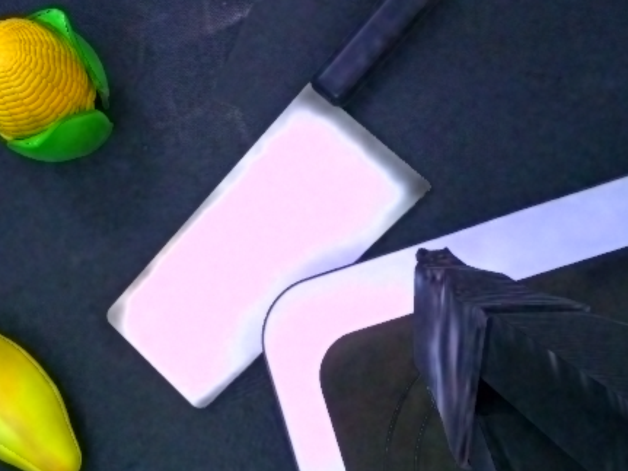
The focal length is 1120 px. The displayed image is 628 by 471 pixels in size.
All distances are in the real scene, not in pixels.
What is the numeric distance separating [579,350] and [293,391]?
0.789 ft

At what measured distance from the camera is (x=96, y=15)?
1.384 ft

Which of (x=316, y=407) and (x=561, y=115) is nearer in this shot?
(x=316, y=407)

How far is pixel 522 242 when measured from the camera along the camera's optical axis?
1.129ft

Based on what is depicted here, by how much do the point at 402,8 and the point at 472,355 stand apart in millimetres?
265

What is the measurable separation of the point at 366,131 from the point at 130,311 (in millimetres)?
105

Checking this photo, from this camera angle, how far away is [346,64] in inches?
15.22

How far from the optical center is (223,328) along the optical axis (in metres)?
0.39

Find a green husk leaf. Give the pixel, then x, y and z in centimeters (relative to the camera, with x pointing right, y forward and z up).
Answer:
[51, 15], at (-8.7, 36.3, 7.3)

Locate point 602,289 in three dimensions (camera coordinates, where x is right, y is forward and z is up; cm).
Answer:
(8.5, 33.7, -1.6)

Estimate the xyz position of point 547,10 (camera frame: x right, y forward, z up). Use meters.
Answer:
(0.079, 0.388, 0.077)

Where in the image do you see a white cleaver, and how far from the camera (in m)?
(308, 218), 0.389 m

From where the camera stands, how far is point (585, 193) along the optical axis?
0.34m

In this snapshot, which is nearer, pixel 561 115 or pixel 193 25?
pixel 561 115

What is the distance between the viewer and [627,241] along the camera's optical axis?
338 mm

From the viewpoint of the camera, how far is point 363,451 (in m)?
0.34

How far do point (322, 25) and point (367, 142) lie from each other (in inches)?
1.90

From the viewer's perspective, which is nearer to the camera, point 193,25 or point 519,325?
point 519,325

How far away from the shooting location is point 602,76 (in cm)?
38.1
